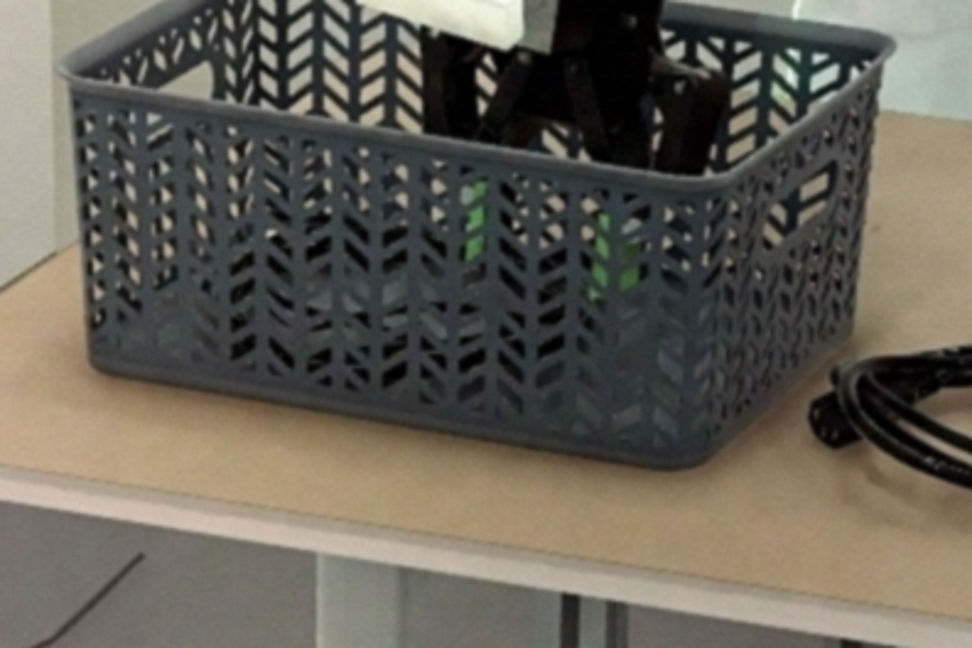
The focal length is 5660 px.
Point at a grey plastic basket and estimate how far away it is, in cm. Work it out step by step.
Pixel: (636, 364)
Edge pixels: (74, 149), (861, 264)
Size in the image = √((861 − 74)² + (264 − 149)²) = 795 px
Real size ≈ 33.8 cm
Distance = focal length × real size ÷ size in the image = 5660 × 33.8 ÷ 795 = 240.6 cm
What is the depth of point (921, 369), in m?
2.366
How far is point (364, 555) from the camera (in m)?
2.256
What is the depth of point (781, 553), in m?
2.227
